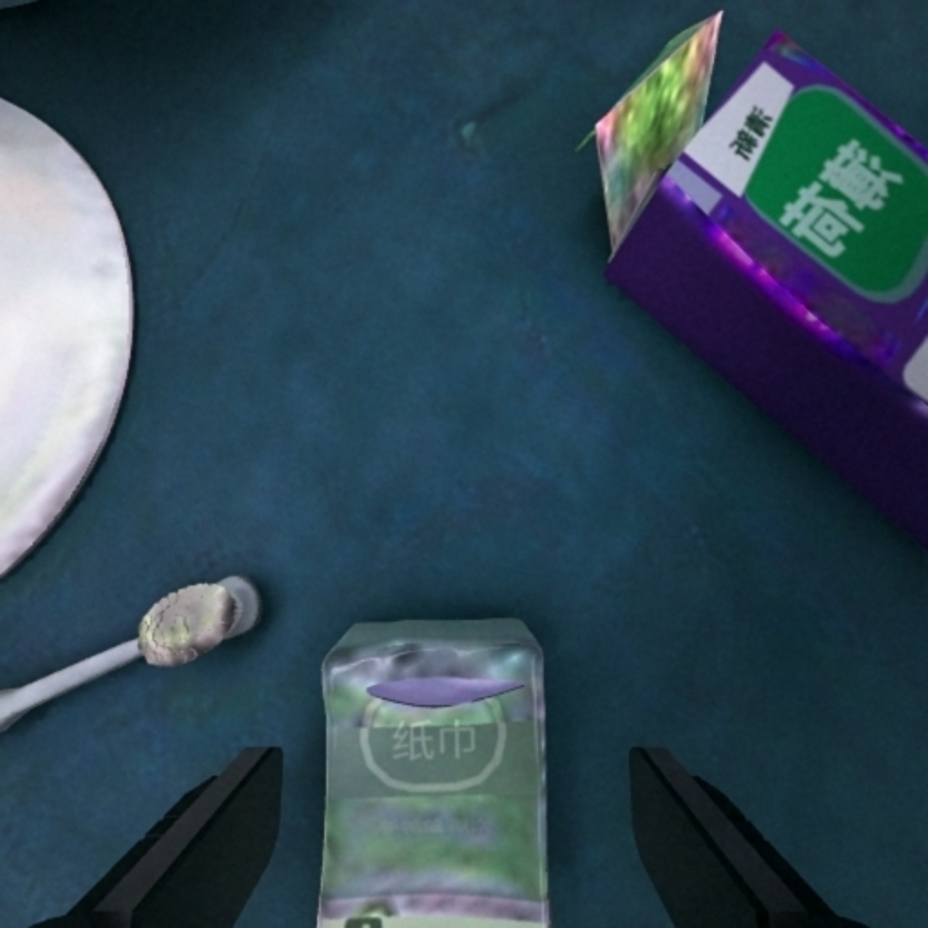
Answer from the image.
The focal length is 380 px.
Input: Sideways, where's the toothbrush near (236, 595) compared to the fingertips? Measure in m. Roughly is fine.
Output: left: 0.06 m
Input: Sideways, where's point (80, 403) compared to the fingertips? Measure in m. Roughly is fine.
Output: left: 0.12 m
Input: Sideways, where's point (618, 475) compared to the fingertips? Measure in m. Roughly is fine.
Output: right: 0.05 m
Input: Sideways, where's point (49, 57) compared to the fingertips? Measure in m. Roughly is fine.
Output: left: 0.15 m
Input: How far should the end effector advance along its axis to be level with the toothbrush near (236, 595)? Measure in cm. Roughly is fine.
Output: 2 cm
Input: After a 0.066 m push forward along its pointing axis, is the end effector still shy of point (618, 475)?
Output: no
